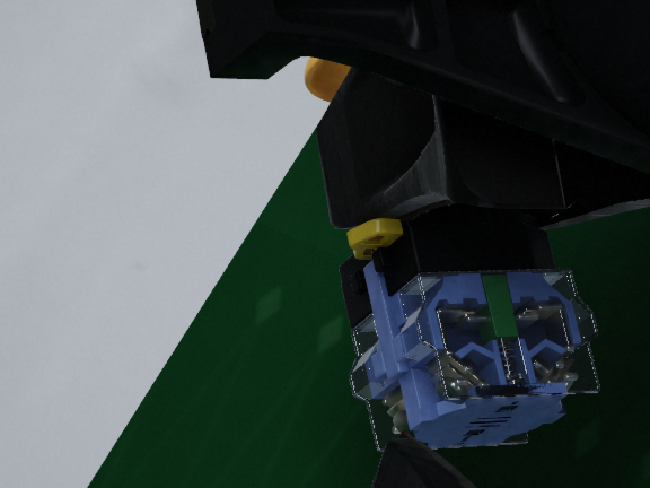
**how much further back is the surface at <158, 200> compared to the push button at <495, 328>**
From the viewpoint, the surface at <158, 200> is farther than the push button at <495, 328> by approximately 0.232 meters.

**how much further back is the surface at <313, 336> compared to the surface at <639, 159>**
From the viewpoint, the surface at <313, 336> is farther than the surface at <639, 159> by approximately 0.179 meters.

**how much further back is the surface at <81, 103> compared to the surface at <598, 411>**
From the viewpoint, the surface at <81, 103> is farther than the surface at <598, 411> by approximately 0.140 meters.

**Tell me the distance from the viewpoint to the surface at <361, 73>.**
The z-distance from the camera to the surface at <361, 73> is 0.580 meters.

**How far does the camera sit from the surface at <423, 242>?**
The depth of the surface at <423, 242> is 0.577 meters.

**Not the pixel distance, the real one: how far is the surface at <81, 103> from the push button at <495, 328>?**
Taking depth into account, the surface at <81, 103> and the push button at <495, 328> are 0.270 meters apart.

